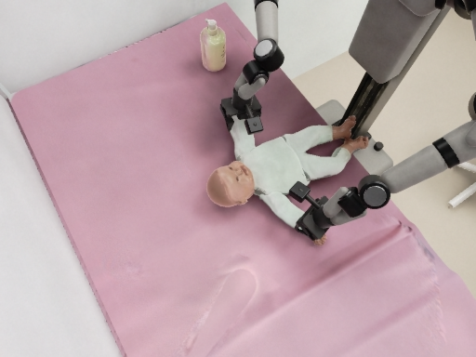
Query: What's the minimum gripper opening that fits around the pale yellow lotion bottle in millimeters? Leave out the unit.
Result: 79
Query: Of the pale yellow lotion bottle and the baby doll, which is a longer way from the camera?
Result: pale yellow lotion bottle
